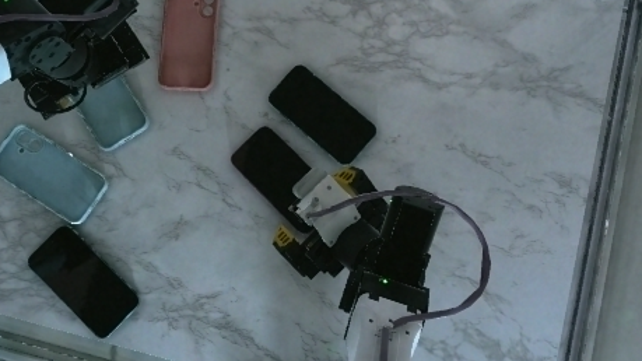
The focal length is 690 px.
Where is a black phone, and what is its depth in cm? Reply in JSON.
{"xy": [63, 258], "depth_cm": 89.8}
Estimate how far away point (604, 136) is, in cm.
102.0
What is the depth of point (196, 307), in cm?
89.9
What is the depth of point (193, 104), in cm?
95.4
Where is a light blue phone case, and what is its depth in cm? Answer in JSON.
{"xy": [41, 168], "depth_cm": 92.8}
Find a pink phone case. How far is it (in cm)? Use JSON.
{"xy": [181, 13], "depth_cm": 97.7}
